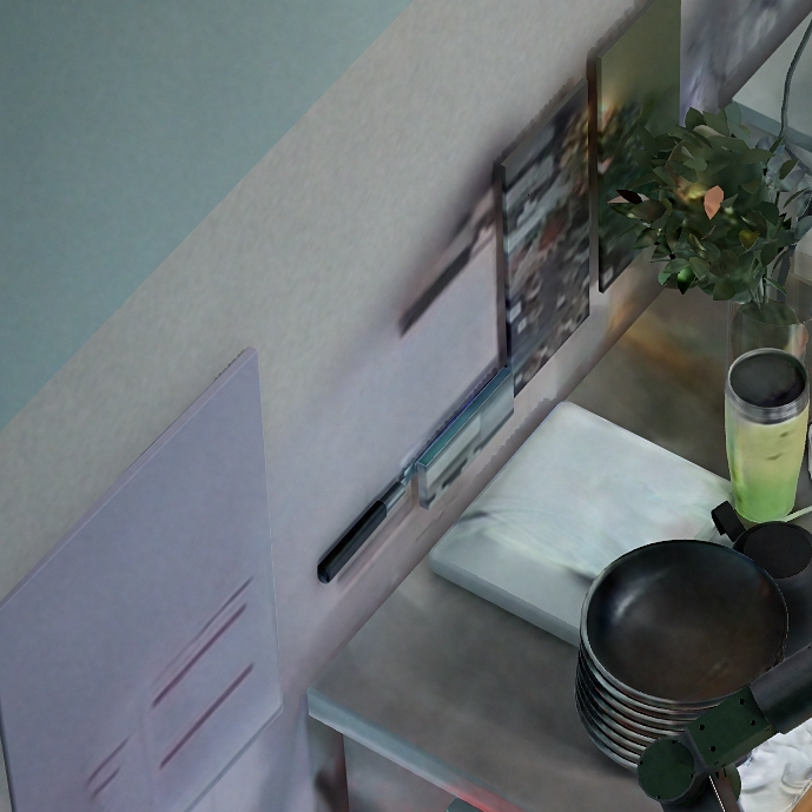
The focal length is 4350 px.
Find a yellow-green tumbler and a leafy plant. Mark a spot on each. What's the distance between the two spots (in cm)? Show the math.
Yellow-green tumbler: pixel (761, 429), depth: about 454.1 cm
Leafy plant: pixel (719, 212), depth: about 452.3 cm
Difference in the image plane: about 23.0 cm
Depth difference = 454.1 - 452.3 = 1.8 cm
Distance = sqrt(difference in the image plane^2 + depth difference^2) = sqrt(23.0^2 + 1.8^2) = 23.1 cm
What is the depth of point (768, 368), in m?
4.569
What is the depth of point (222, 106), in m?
3.845
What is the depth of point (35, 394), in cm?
377.2
